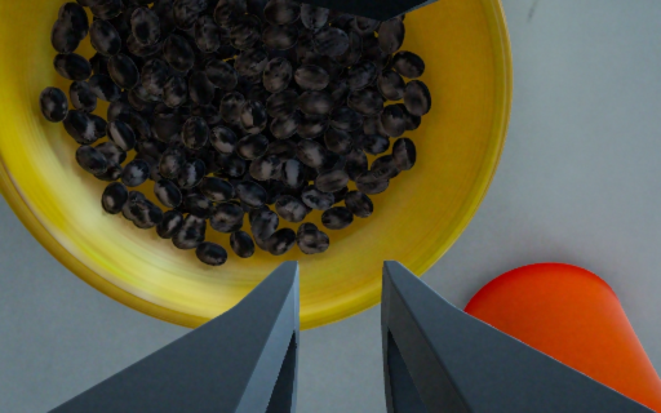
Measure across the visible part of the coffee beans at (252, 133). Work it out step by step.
Physical size ≈ 10.4 cm
Opposite edges: (68, 133), (402, 133)
Apparent size = 402 - 68 = 334 px
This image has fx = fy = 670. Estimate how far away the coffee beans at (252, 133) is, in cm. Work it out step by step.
Distance = focal length * physical size / apparent size = 670 * 10.4 / 334 = 20.9 cm
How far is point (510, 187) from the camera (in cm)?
25.2
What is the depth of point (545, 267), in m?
0.261
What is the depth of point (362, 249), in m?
0.223
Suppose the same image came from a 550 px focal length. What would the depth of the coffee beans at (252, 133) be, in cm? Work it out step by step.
Distance = focal length * physical size / apparent size = 550 * 10.4 / 334 = 17.1 cm
